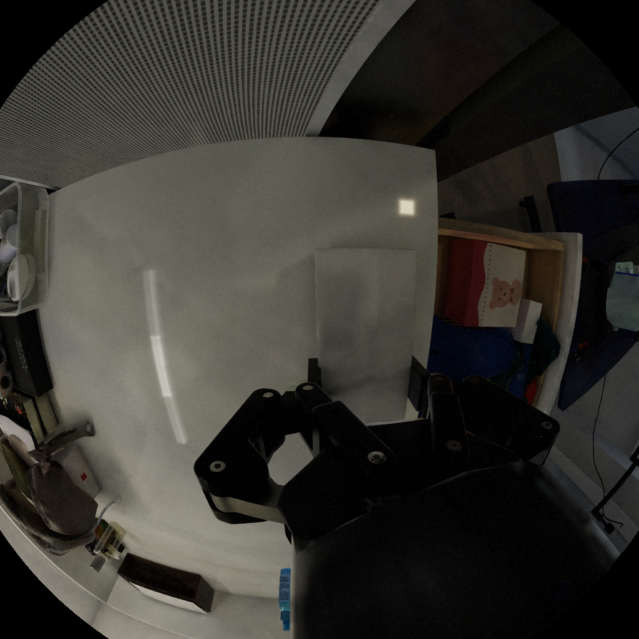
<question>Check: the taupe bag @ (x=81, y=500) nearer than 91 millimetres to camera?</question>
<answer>no</answer>
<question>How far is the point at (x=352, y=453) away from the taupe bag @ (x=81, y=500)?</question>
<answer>Straight-line distance, the point at (x=352, y=453) to the taupe bag @ (x=81, y=500): 403 millimetres.</answer>
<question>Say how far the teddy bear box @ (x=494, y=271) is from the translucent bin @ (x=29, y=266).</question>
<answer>The actual distance between the teddy bear box @ (x=494, y=271) and the translucent bin @ (x=29, y=266) is close to 603 millimetres.</answer>
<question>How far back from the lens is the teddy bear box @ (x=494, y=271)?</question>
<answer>The camera sees the teddy bear box @ (x=494, y=271) at a depth of 334 millimetres.</answer>
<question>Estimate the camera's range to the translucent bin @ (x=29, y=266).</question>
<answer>The camera depth at the translucent bin @ (x=29, y=266) is 153 millimetres.</answer>
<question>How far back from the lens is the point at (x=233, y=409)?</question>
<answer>In camera coordinates, the point at (x=233, y=409) has a depth of 225 millimetres.</answer>
